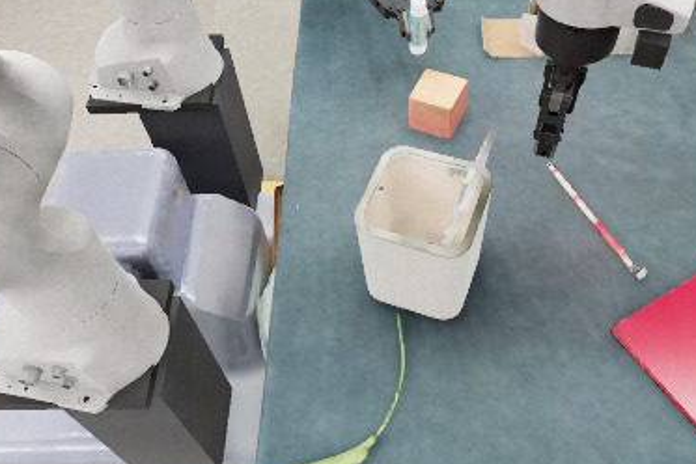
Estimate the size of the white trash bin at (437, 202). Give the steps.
Actual size ≈ 20.0 cm
Edge pixels: (403, 307), (432, 153)
Size in pixels = sqrt((432 - 403)^2 + (307 - 153)^2) = 157 px
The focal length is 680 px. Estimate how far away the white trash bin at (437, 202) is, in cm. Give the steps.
Depth = focal length * actual size / size in pixels = 680 * 20.0 / 157 = 86.6 cm
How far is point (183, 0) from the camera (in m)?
1.013
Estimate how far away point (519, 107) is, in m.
1.072
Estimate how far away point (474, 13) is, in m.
1.213
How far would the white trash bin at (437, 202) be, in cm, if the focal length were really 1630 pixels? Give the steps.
Depth = focal length * actual size / size in pixels = 1630 * 20.0 / 157 = 207.6 cm
